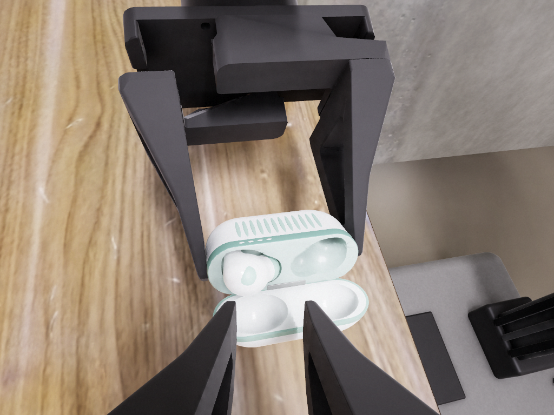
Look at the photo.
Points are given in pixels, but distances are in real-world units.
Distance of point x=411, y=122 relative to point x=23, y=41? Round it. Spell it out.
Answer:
One hundred fourteen centimetres.
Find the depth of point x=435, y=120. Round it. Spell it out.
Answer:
One hundred twenty-five centimetres.
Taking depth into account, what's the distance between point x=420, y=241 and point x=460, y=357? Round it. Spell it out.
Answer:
Forty-five centimetres.
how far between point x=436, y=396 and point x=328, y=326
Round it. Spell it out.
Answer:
Ninety-one centimetres.
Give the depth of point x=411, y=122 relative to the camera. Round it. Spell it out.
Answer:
One hundred twenty-three centimetres.
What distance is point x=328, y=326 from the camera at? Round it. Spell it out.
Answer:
Nine centimetres.
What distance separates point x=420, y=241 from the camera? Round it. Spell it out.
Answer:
One hundred twenty-seven centimetres.
